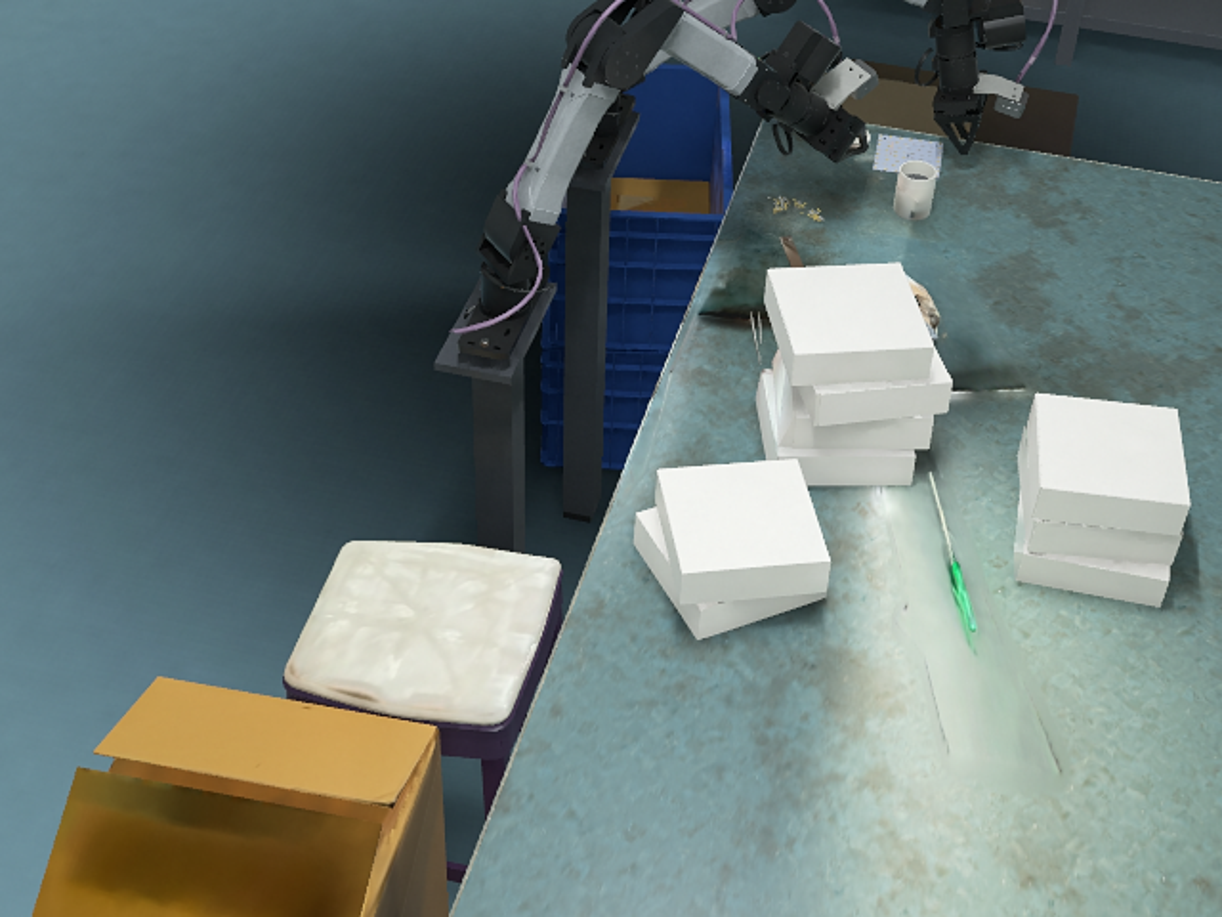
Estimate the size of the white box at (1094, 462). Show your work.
True span ≈ 17.2 cm
Endpoints: (1029, 455), (1185, 473)
Apparent span = √((1185 − 1029)² + (473 − 455)²) = 157 px
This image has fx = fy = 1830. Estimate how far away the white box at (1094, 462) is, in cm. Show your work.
Depth = focal length × true span / apparent span = 1830 × 17.2 / 157 = 200.5 cm
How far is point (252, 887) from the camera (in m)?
1.951
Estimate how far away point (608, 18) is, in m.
2.236
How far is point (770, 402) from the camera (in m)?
2.263
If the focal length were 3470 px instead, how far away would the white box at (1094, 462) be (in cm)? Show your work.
Depth = focal length × true span / apparent span = 3470 × 17.2 / 157 = 380.2 cm
